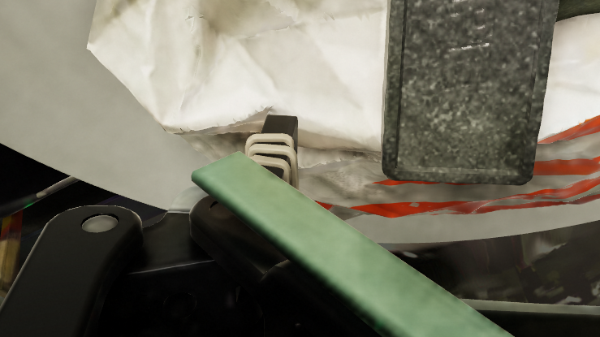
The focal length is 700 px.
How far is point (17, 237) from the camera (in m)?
1.86
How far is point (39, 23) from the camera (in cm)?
28.2
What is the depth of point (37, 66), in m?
0.30
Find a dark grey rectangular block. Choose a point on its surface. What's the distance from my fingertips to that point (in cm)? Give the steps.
Where the fingertips would meet: pixel (474, 138), depth: about 17.0 cm
Dark grey rectangular block: pixel (475, 115), depth: about 21.6 cm
Ahead = object depth - fingertip depth = 21.6 - 17.0 = 4.6 cm
Right of the fingertips: about 0.8 cm
Down from the fingertips: about -0.5 cm
Straight-line distance = sqrt(ahead^2 + right^2 + down^2) = sqrt(4.6^2 + 0.8^2 + (-0.5)^2) = 4.7 cm
